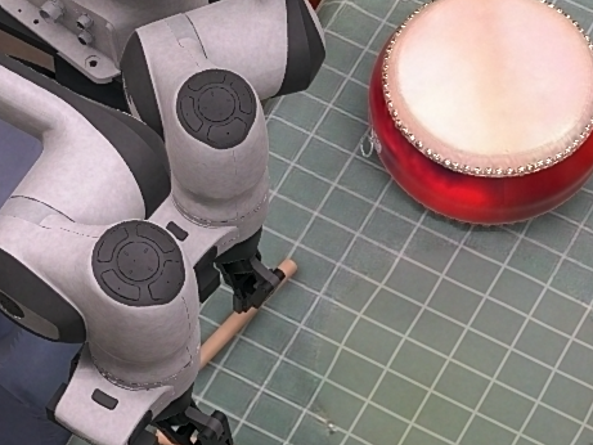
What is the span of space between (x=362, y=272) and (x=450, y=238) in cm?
9.8

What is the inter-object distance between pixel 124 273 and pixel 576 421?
2.547 ft

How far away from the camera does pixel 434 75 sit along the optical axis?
278.7cm

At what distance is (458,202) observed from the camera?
109.61 inches

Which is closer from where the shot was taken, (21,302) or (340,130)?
(21,302)

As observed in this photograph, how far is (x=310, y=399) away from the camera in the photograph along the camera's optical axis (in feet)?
9.073

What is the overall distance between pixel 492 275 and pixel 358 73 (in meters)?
0.268

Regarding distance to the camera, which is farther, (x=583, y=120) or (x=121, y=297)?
(x=583, y=120)

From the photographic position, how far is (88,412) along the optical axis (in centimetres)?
222.4

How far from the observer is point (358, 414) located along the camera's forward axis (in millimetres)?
2758

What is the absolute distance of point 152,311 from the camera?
2115 mm

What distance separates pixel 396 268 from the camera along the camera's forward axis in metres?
2.834

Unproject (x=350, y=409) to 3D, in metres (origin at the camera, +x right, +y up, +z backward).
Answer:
(0.053, -0.182, -2.761)

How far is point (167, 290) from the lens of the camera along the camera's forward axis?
211.7cm

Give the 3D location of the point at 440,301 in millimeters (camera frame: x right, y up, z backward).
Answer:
(143, -79, -2817)

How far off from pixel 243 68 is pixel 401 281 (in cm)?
42.7

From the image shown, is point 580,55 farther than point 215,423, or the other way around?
point 580,55

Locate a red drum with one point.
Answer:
(462, 86)
